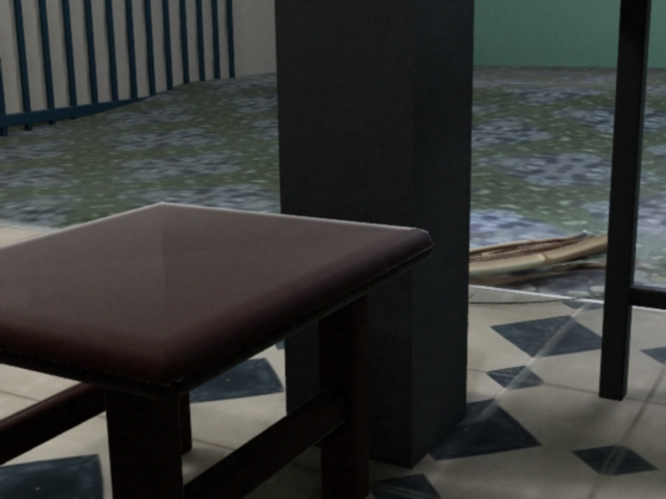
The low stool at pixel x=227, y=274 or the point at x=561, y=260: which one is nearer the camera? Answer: The low stool at pixel x=227, y=274
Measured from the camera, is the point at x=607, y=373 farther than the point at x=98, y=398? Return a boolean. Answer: True
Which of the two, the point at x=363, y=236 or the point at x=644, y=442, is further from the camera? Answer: The point at x=644, y=442
